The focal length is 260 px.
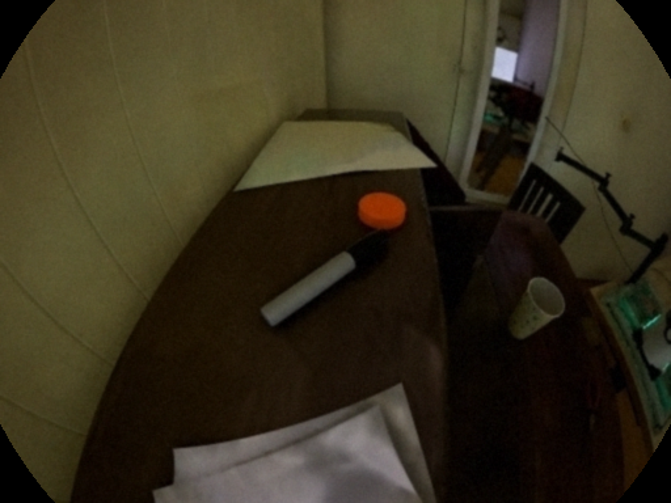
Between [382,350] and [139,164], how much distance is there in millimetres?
277

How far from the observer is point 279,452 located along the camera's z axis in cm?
12.2

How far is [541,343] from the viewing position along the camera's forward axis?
1.317ft

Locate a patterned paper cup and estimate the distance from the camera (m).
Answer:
[549,300], 0.382 m

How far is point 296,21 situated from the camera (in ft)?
1.645

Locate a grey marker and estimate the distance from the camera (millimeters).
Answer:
(281, 309), 185 millimeters

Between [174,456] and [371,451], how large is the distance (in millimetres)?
129

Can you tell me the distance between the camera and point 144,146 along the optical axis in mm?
197

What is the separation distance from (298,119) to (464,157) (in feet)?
2.845

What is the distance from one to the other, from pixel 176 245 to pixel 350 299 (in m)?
0.219

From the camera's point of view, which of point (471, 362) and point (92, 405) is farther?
point (471, 362)

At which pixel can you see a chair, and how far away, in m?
(575, 210), 0.678 m

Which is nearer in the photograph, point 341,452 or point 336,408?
point 341,452

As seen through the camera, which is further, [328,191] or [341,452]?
[328,191]

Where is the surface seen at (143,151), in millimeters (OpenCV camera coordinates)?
(-193, -101, 197)

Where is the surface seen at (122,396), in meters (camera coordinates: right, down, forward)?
(-0.172, 0.117, 0.137)

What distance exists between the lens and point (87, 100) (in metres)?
0.114

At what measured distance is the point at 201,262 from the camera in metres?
0.241

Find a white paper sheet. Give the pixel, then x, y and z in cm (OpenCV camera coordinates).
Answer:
(378, 142), at (7.8, -20.2, 44.6)

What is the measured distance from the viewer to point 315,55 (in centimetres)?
72.1

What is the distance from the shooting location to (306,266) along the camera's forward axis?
0.235m
